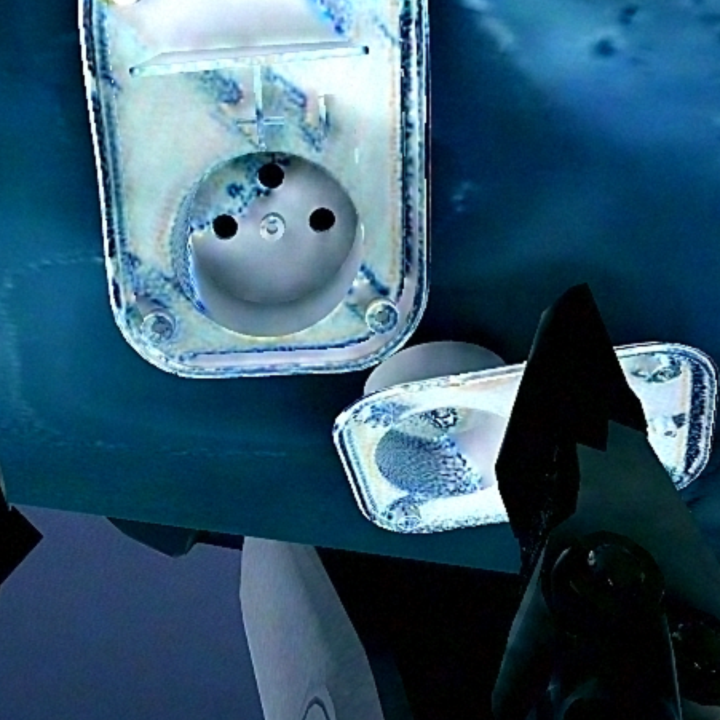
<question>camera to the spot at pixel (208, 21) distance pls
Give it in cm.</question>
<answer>About 13.6 centimetres</answer>
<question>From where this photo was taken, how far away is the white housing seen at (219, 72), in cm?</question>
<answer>About 13.9 centimetres</answer>
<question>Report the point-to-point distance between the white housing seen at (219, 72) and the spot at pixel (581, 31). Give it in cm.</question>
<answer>About 6.5 centimetres</answer>
